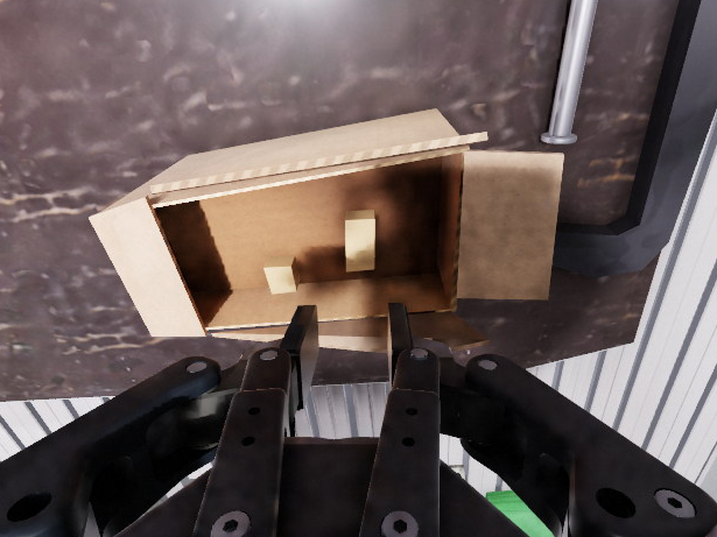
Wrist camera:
Prompt: Can you tell if the spot at <540, 436> is closer to the camera than the spot at <286, 291>? True or false?
Response: true

Prompt: What's the difference between how far the wooden block at <359, 259> is and how far the spot at <136, 433> is from the camera? Use m.
Response: 0.156 m

Prompt: Kindly provide the distance between the spot at <286, 456> and the wooden block at <359, 259>. Use m.
Response: 0.173 m

